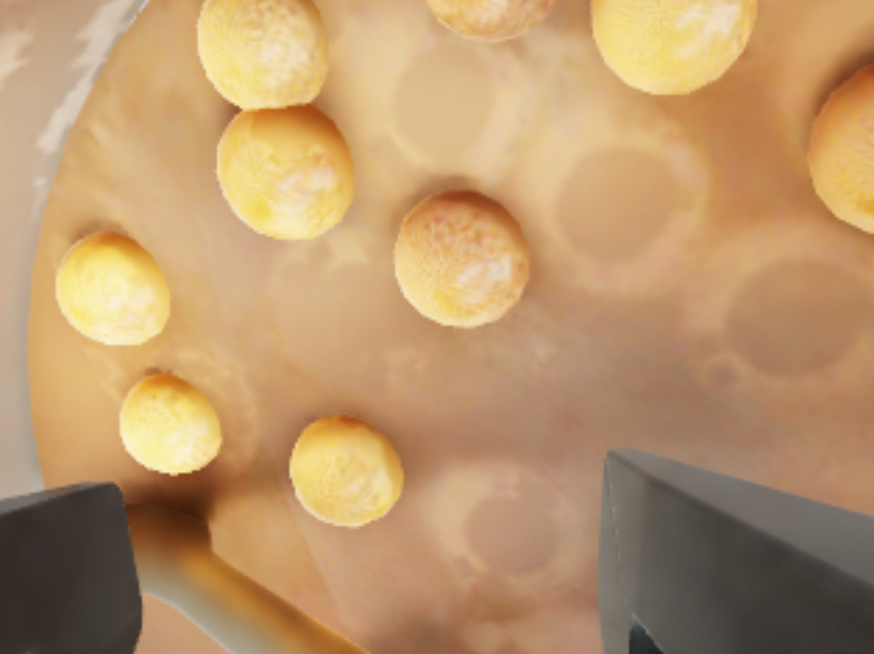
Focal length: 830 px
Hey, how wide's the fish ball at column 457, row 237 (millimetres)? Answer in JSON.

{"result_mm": 24}

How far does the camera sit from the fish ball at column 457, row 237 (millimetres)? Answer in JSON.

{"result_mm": 147}

